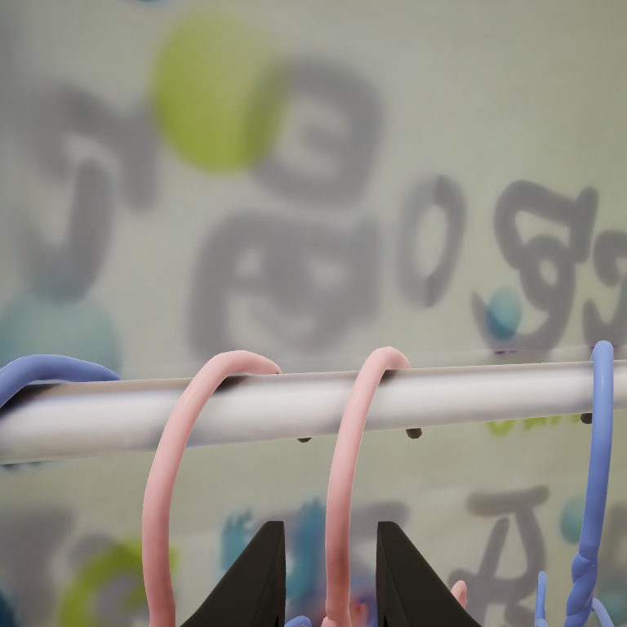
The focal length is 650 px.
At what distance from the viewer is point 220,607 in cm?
7.7

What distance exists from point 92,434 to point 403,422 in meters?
0.059

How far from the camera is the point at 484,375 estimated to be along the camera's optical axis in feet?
0.452

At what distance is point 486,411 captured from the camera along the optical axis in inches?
5.37

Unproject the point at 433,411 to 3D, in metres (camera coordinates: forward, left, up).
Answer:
(0.130, -0.024, -0.020)

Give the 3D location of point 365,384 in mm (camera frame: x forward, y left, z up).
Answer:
(119, -9, -13)

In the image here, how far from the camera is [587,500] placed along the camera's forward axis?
0.141 metres

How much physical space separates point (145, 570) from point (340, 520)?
0.033m

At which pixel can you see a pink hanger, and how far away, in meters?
(190, 400), 0.104 meters

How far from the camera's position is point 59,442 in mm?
101

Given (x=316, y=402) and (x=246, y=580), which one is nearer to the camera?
(x=246, y=580)

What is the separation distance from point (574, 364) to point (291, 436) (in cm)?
7.3

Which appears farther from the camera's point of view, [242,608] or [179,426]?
[179,426]

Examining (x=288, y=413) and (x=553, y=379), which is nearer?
(x=288, y=413)

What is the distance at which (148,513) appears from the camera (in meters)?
0.098

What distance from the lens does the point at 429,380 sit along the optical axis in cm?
13.1

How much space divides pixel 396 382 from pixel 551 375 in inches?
1.60

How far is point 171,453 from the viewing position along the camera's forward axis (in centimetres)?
10.0

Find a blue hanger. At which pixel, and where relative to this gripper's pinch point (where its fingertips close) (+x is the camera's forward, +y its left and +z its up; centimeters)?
(589, 544), offset (3.1, -5.7, -1.0)
